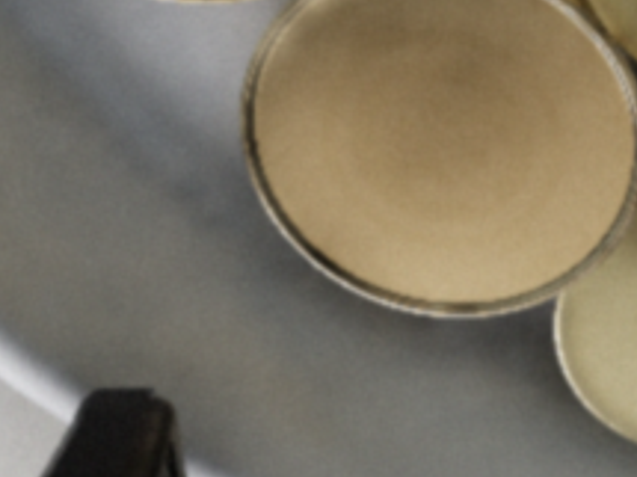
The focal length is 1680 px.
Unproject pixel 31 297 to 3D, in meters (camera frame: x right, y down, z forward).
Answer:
(-0.023, 0.005, 0.138)

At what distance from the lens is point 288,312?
5.90 inches

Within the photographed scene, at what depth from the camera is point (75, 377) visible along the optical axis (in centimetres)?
14.0

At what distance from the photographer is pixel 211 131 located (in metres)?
0.144

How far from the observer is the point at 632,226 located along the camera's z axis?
139mm

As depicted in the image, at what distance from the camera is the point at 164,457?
0.118 meters

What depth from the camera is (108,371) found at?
5.56 inches

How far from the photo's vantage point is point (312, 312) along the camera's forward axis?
151 mm

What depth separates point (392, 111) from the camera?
13.6cm

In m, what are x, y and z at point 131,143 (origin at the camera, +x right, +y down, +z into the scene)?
(-0.016, -0.008, 0.143)

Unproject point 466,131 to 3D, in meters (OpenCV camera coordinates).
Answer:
(0.012, -0.009, 0.135)

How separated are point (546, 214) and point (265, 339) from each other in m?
0.028

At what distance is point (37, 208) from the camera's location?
0.139 m

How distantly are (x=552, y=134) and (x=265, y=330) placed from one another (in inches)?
1.26
